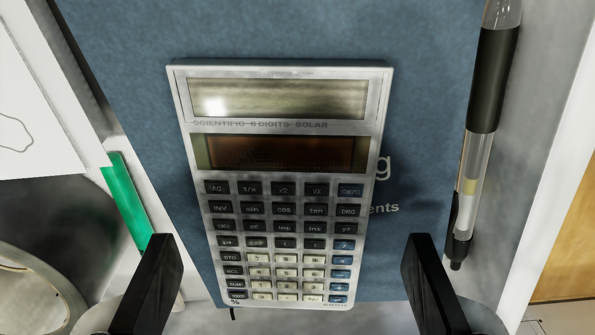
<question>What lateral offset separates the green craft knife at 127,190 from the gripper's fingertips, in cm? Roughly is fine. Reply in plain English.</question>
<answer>Should be 9 centimeters to the left.</answer>
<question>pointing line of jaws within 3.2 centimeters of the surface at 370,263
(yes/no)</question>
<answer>No.</answer>
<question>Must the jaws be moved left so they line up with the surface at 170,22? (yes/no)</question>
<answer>Yes.</answer>
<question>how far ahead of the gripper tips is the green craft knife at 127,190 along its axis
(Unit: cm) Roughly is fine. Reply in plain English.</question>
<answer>Approximately 4 centimeters.</answer>
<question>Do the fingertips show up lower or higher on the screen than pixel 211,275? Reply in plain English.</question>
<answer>The fingertips are higher in the photo.</answer>
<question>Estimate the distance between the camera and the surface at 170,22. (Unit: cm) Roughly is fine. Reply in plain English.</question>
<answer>Maybe 10 centimeters.</answer>
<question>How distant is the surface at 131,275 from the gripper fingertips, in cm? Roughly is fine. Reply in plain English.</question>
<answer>It's 16 centimeters.</answer>
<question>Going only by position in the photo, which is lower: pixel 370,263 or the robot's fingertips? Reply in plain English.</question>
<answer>In the photo, pixel 370,263 appears lower than the robot's fingertips.</answer>
